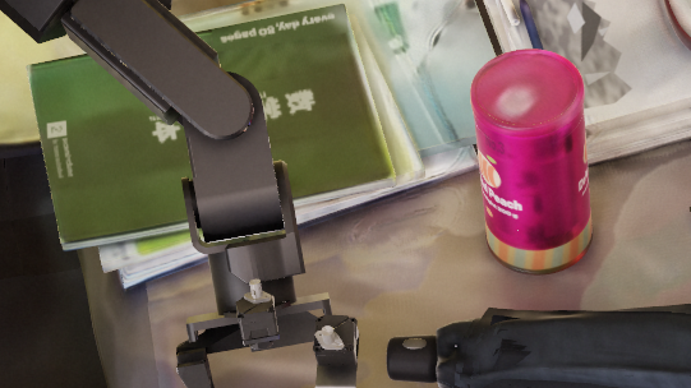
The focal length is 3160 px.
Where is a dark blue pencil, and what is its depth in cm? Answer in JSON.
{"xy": [525, 8], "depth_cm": 248.0}
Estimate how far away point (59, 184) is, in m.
2.413
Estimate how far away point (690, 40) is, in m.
2.412
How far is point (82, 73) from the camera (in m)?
2.494
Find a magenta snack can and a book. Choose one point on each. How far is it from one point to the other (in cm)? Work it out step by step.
Magenta snack can: pixel (548, 227), depth ≈ 230.7 cm
Book: pixel (625, 151), depth ≈ 241.0 cm
Offset in the image plane ≈ 8.8 cm
Depth offset = 241.0 - 230.7 = 10.3 cm
Total distance = √(offset in the image plane² + depth offset²) = √(8.8² + 10.3²) = 13.5 cm
